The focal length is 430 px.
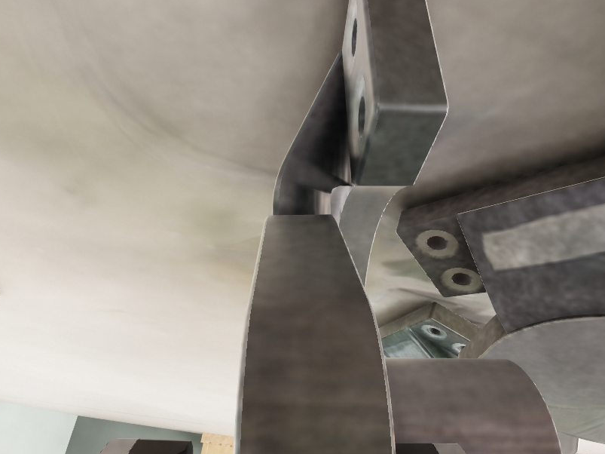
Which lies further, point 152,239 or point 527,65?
point 152,239

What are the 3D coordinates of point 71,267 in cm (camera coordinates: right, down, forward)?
(-23.1, 4.0, 42.8)

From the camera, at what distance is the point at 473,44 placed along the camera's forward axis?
0.15 m

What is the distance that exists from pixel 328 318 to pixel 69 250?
387 mm

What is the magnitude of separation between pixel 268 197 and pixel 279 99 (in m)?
0.08

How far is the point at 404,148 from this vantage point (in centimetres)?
11.0

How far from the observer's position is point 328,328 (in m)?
0.06

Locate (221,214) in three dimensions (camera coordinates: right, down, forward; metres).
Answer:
(-0.055, -0.008, 0.290)

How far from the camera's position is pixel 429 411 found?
11.5cm

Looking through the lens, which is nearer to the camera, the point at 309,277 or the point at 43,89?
the point at 309,277

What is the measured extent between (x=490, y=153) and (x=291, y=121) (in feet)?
0.31

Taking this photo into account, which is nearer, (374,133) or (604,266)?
(374,133)

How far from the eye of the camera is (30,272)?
46.2cm

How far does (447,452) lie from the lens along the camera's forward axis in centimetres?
7.7

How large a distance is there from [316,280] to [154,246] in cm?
30.5

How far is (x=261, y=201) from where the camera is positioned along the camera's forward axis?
0.27 m

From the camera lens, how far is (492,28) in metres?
0.15

